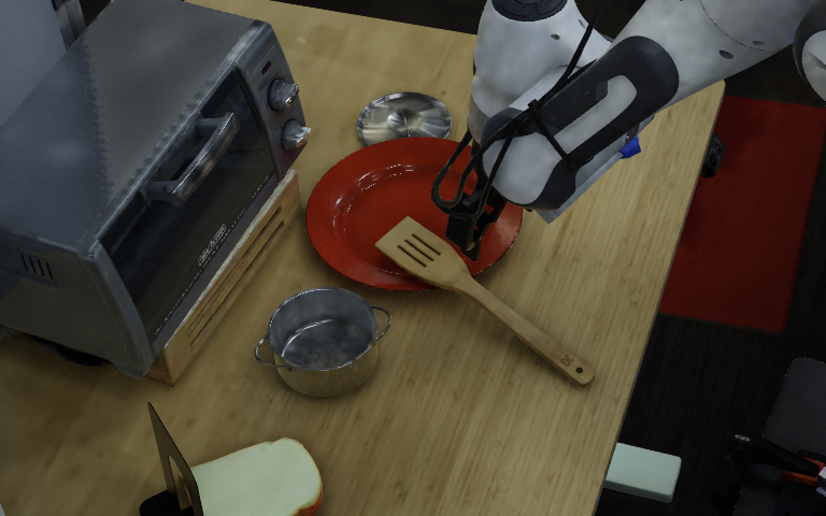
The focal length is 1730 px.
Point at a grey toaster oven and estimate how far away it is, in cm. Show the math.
Position in the image: (189, 89)
Opposite edges: (17, 329), (238, 15)
Apparent size = sqrt((238 - 17)^2 + (329 - 15)^2) = 384 px
True size: about 42.8 cm
Distance from the camera = focal length * true size / apparent size = 1730 * 42.8 / 384 = 192.8 cm
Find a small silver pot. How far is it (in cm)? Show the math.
Position in the image: (340, 334)
Opposite edges: (272, 314), (374, 365)
Apparent size = sqrt((374 - 272)^2 + (365 - 314)^2) = 114 px
True size: about 12.6 cm
Distance from the camera = focal length * true size / apparent size = 1730 * 12.6 / 114 = 191.2 cm
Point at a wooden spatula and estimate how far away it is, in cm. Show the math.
Position in the image: (437, 258)
Opposite edges: (389, 231), (595, 373)
Apparent size = sqrt((595 - 389)^2 + (373 - 231)^2) = 250 px
True size: about 29.6 cm
Distance from the camera = focal length * true size / apparent size = 1730 * 29.6 / 250 = 204.8 cm
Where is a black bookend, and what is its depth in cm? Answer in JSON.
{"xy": [166, 503], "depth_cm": 179.8}
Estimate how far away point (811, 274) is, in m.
3.028
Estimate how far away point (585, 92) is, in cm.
142.0
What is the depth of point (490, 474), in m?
1.805
